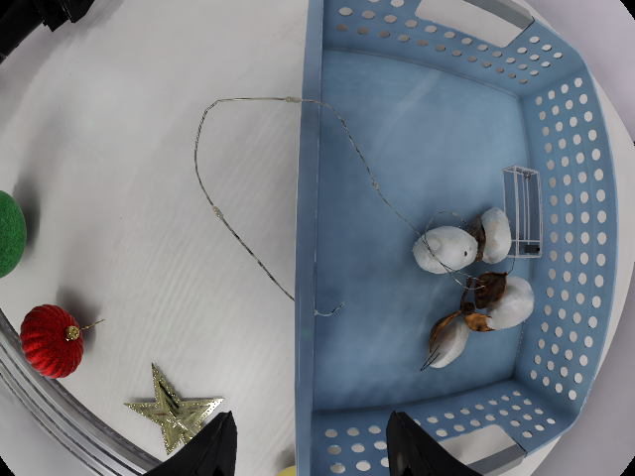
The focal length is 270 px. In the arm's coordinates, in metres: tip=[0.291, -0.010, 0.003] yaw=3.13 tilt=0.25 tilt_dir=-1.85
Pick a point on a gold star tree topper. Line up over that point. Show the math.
Gold star tree topper: at (170, 407)
Spot straight below the gripper: (311, 423)
Error right in the picture ≈ -0.101 m
Error up in the picture ≈ -0.058 m (measured parallel to the ground, though from here the point appears above the landing spot)
Picture right, in the arm's axes = (cos(yaw), sin(yaw)) = (cos(3.13), sin(3.13)) = (-1.000, 0.012)
Picture up, in the arm's axes = (-sin(yaw), cos(yaw)) = (-0.012, -1.000)
Move = error right * picture right + error up * picture up = -0.101 * (-1.000, 0.012) + (-0.058) * (-0.012, -1.000) = (0.102, 0.057) m
Target = tip + move = (0.291, -0.010) + (0.102, 0.057) = (0.393, 0.047) m
Distance to move = sqrt(0.102^2 + 0.057^2) = 0.117 m
Lined up before the move (within 0.02 m)? 0.117 >= 0.02, so no
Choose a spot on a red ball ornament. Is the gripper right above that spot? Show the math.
Red ball ornament: at (55, 333)
Spot straight below the gripper: (311, 423)
Error right in the picture ≈ -0.174 m
Error up in the picture ≈ 0.003 m
Picture right, in the arm's axes = (cos(yaw), sin(yaw)) = (cos(3.13), sin(3.13)) = (-1.000, 0.012)
Picture up, in the arm's axes = (-sin(yaw), cos(yaw)) = (-0.012, -1.000)
Move = error right * picture right + error up * picture up = -0.174 * (-1.000, 0.012) + 0.003 * (-0.012, -1.000) = (0.174, -0.005) m
Target = tip + move = (0.291, -0.010) + (0.174, -0.005) = (0.465, -0.015) m
Distance to move = sqrt(0.174^2 + (-0.005)^2) = 0.174 m
Lined up (within 0.02 m)? 0.174 >= 0.02, so no
